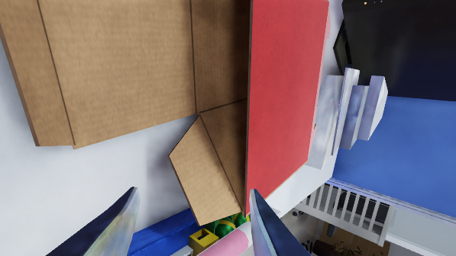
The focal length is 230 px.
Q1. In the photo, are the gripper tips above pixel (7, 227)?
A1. yes

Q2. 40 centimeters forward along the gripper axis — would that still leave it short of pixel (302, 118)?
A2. no

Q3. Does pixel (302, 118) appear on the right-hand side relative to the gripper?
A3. yes

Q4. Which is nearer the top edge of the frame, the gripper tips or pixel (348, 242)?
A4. the gripper tips

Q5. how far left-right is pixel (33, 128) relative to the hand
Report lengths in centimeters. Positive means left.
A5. 9.0

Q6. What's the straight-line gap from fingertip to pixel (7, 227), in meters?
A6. 0.129

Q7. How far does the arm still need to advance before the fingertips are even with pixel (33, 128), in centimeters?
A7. 3.1

